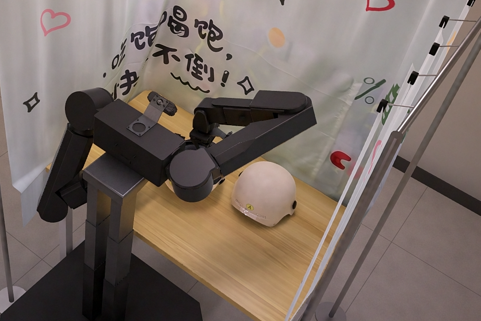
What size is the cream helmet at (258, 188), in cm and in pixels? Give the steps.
Actual span ≈ 22.6 cm
Opposite edges: (238, 178), (295, 207)
Span in pixels = √((295 - 238)² + (207 - 178)²) = 64 px
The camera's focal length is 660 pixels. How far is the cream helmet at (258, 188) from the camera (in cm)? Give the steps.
Distance from the camera = focal length · actual span / span in pixels = 660 · 22.6 / 64 = 233.1 cm
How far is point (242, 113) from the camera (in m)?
2.004
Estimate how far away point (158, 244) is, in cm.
219.2
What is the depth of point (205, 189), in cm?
185.0
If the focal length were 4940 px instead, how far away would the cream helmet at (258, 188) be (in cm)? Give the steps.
Distance from the camera = focal length · actual span / span in pixels = 4940 · 22.6 / 64 = 1744.4 cm
